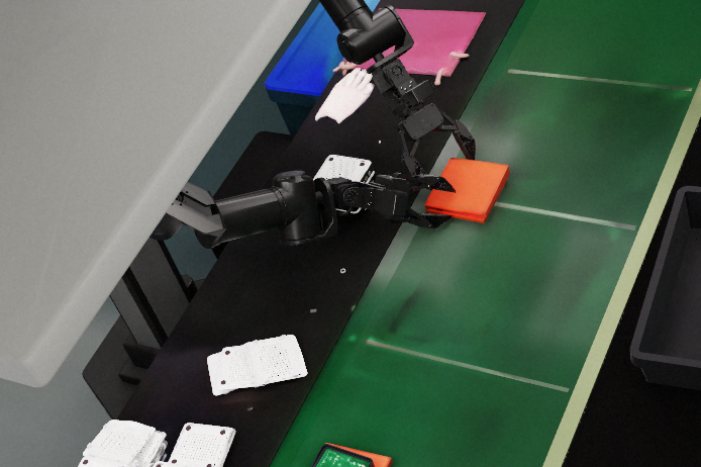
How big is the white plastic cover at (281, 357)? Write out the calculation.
Real size ≈ 10.2 cm
Edges: (248, 364), (301, 354)
Apparent size = √((301 − 248)² + (364 − 354)²) = 54 px
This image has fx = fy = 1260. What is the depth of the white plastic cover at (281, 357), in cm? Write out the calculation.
Distance from the camera = focal length × real size ÷ apparent size = 1260 × 10.2 ÷ 54 = 238.0 cm
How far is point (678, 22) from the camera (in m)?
2.717
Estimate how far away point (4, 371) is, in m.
1.026
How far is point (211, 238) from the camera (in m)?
2.217
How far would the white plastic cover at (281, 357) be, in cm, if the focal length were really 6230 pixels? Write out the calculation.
Distance from the camera = focal length × real size ÷ apparent size = 6230 × 10.2 ÷ 54 = 1176.8 cm
